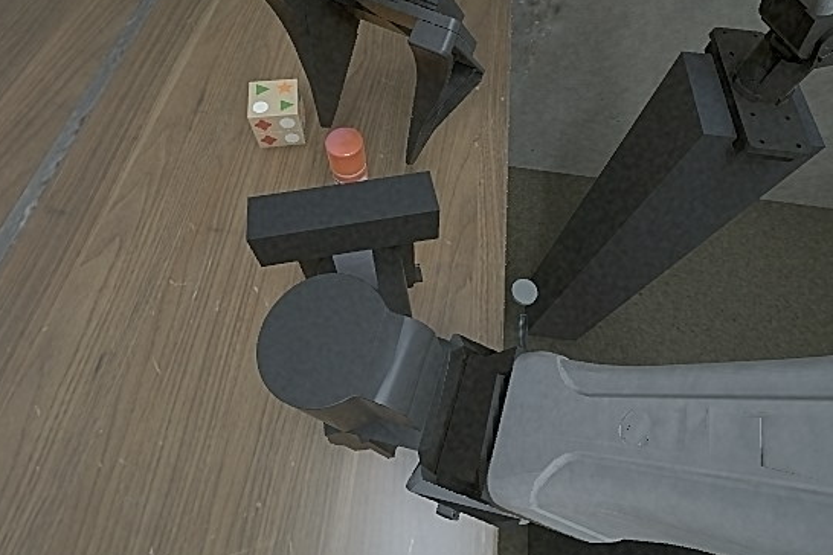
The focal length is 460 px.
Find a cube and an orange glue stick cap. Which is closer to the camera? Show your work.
Cube: pixel (283, 127), depth ≈ 47.5 cm
Orange glue stick cap: pixel (351, 151), depth ≈ 32.8 cm
Comparison: 32.8 < 47.5
Closer to the camera: orange glue stick cap
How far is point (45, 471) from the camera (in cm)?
34.3
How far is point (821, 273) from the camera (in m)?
1.418
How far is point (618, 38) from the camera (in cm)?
109.4
